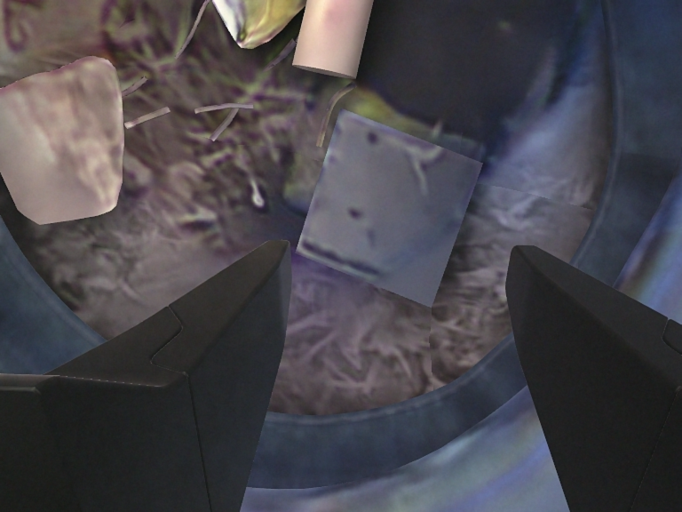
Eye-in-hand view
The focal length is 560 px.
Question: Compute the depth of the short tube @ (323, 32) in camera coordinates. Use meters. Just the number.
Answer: 0.321

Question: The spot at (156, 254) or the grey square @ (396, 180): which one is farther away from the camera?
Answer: spot at (156, 254)

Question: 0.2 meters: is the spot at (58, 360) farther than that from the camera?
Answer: yes

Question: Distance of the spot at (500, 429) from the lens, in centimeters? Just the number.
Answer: 25.6

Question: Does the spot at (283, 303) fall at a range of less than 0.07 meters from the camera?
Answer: no

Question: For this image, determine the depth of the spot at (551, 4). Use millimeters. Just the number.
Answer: 320

